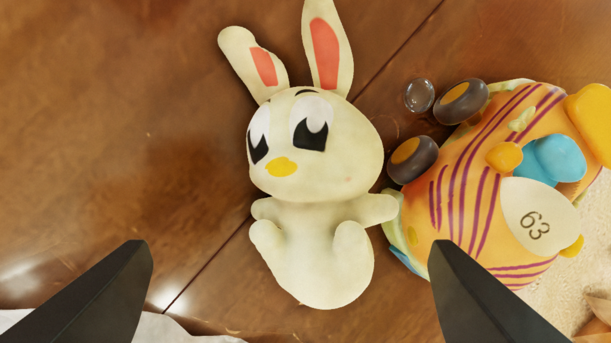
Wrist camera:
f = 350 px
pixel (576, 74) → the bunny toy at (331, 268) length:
0.22 metres
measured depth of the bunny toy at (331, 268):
0.15 metres
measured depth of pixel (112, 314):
0.08 metres
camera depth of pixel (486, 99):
0.18 metres
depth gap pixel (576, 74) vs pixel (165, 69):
0.07 metres
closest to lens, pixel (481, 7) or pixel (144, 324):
Pixel (144, 324)
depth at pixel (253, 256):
0.18 metres
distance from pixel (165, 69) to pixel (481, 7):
0.18 metres
